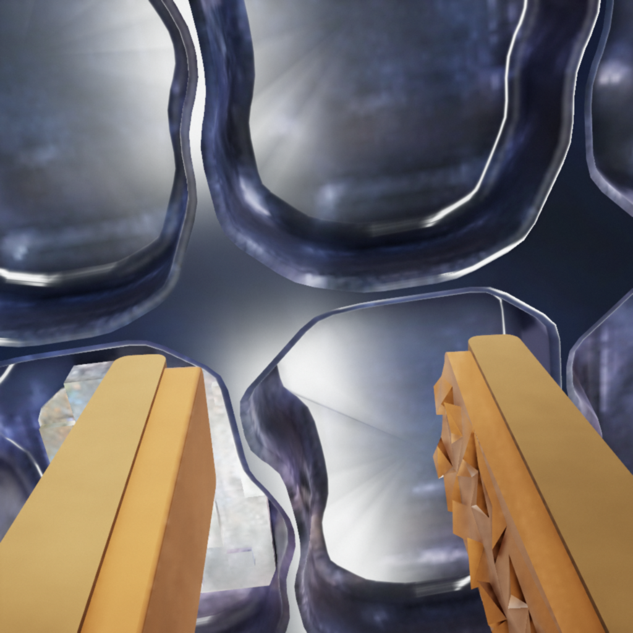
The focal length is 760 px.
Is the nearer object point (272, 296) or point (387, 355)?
point (272, 296)

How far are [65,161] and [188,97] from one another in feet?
0.098

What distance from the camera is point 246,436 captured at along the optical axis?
122 millimetres

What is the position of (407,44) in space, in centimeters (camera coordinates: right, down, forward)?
(1.4, -4.1, 11.4)

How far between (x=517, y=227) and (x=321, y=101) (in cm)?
3.6

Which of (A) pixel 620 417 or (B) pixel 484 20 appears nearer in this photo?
(B) pixel 484 20

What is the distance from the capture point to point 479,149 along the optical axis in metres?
0.122

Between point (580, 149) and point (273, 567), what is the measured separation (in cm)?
9.9

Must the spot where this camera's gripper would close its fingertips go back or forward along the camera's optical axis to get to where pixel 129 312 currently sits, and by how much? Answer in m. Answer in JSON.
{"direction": "forward", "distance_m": 0.047}

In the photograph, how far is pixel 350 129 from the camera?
0.391 feet

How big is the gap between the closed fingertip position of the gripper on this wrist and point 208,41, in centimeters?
5.6

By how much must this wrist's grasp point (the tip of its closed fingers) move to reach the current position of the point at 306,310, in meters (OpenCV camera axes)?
(-0.002, -0.010, 0.048)

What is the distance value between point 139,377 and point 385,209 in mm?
73

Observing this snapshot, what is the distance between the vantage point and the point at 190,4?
0.311 feet

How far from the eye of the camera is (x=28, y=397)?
0.136 m

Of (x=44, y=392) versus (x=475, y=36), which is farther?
(x=44, y=392)

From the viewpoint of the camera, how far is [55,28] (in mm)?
111

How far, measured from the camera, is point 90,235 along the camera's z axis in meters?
0.124

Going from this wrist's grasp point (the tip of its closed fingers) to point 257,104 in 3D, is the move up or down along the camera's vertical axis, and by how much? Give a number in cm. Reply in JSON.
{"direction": "up", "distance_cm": 4.2}

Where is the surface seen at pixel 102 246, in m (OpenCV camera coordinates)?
(-0.035, -0.012, 0.125)

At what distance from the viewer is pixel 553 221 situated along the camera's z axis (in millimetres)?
109

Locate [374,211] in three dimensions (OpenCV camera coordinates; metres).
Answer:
(0.010, -0.017, 0.125)

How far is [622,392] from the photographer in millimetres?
142

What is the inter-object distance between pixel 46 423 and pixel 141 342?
36mm

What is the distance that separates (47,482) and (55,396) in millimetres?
92
